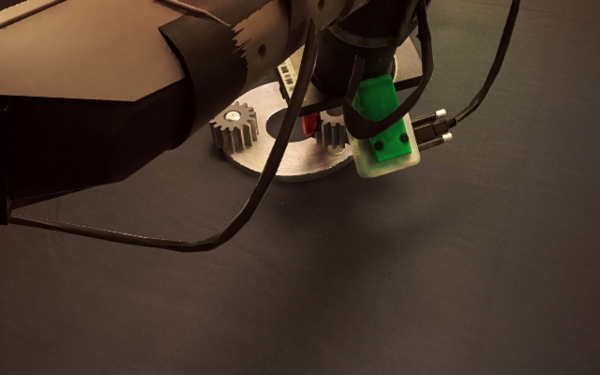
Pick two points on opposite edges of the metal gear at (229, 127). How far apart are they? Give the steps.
Real size: about 4.2 cm
Endpoints: (211, 131), (256, 122)
Apparent size = sqrt((256 - 211)^2 + (131 - 122)^2) = 46 px
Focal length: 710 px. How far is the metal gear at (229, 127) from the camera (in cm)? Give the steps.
Depth = focal length * real size / apparent size = 710 * 4.2 / 46 = 64.8 cm
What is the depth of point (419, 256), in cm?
54.6
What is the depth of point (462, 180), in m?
0.601
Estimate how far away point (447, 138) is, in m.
0.508
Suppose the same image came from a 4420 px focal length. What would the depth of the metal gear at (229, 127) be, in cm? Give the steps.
Depth = focal length * real size / apparent size = 4420 * 4.2 / 46 = 403.6 cm
